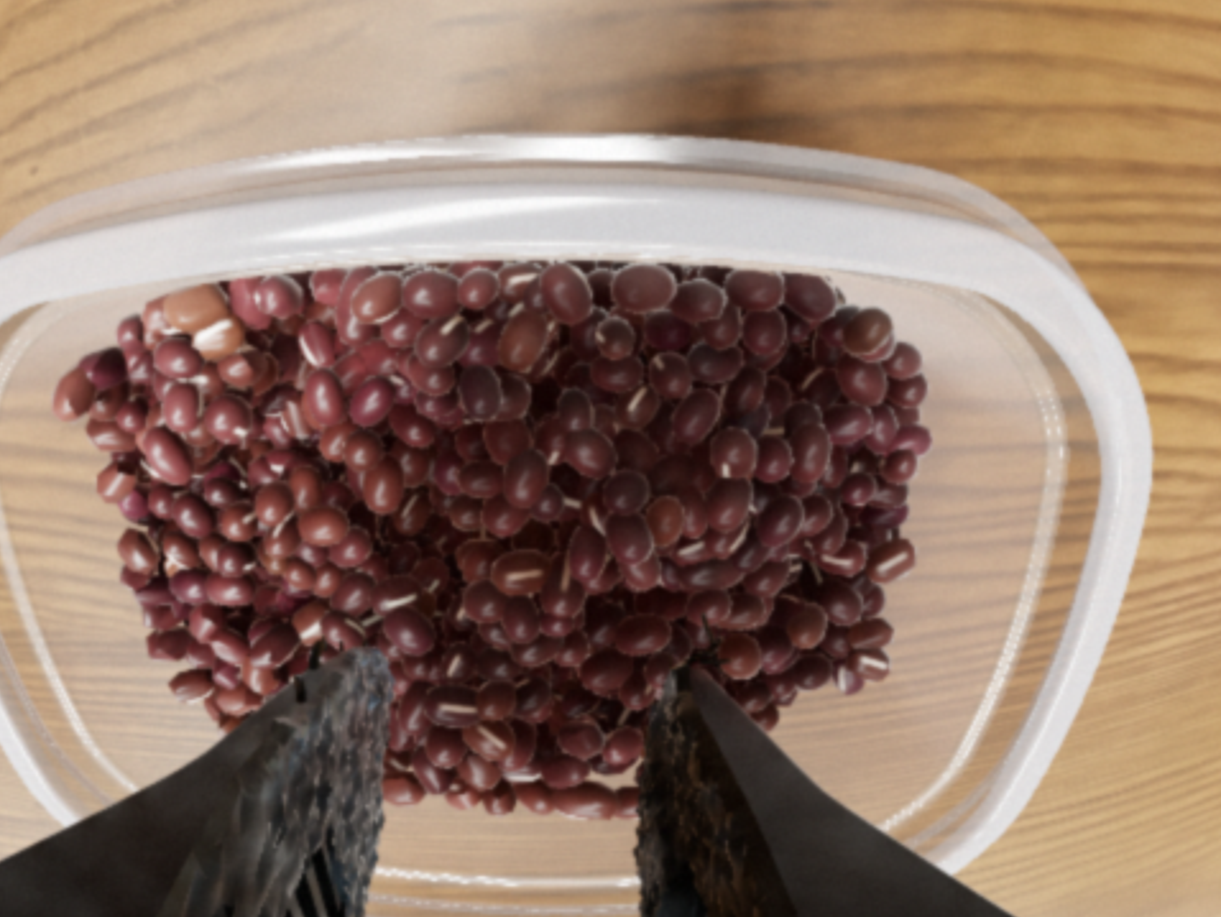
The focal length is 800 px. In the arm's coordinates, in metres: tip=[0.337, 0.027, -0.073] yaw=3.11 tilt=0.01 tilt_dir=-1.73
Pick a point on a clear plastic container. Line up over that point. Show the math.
Clear plastic container: pixel (994, 335)
Spot straight below the gripper: (529, 589)
Offset right in the image ≈ 0.054 m
Offset up in the image ≈ 0.045 m
Image right, in the arm's axes = (cos(yaw), sin(yaw)) = (cos(3.11), sin(3.11)) = (-1.000, 0.032)
Image up, in the arm's axes = (-sin(yaw), cos(yaw)) = (-0.032, -1.000)
Move = offset right × image right + offset up × image up = 0.054 × (-1.000, 0.032) + 0.045 × (-0.032, -1.000) = (-0.055, -0.043) m
New position = tip + move = (0.337, 0.027) + (-0.055, -0.043) = (0.282, -0.016) m
Distance to move = √((-0.055)² + (-0.043)²) = 0.070 m
Lined up before the move (within 0.02 m)? 0.070 ≥ 0.02, so no
